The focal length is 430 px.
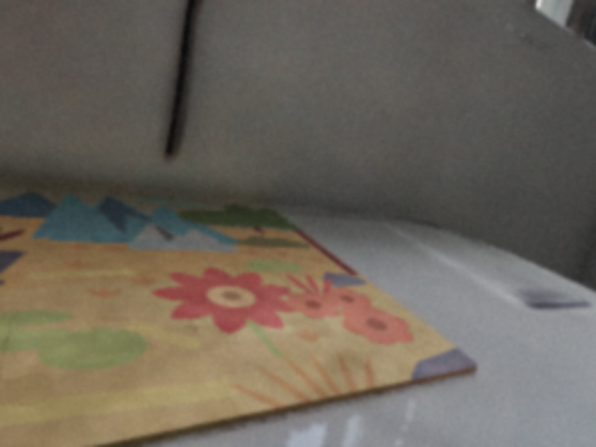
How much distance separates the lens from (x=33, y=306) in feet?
0.513

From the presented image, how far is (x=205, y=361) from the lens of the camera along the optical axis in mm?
141

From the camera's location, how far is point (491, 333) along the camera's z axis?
0.673 ft

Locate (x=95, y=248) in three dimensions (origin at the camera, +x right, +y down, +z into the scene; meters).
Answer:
(-0.085, 0.012, 0.211)

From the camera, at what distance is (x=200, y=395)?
0.125m

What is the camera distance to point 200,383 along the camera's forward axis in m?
0.130

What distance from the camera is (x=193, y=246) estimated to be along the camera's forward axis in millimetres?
237

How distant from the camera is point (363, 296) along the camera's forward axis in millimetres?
213

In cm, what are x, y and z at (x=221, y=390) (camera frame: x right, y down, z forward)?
(-1.9, 4.8, 12.8)

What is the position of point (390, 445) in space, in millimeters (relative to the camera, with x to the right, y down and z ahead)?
(29, 64, 120)

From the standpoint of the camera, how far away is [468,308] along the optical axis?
0.232m

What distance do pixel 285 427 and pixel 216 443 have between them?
0.75 inches

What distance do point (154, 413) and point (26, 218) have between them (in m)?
0.154

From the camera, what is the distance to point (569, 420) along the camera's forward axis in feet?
0.471
